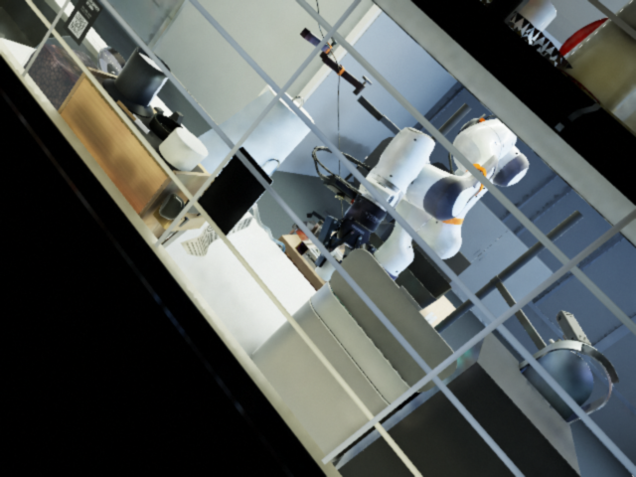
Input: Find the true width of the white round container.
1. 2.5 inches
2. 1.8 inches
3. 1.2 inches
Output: 1
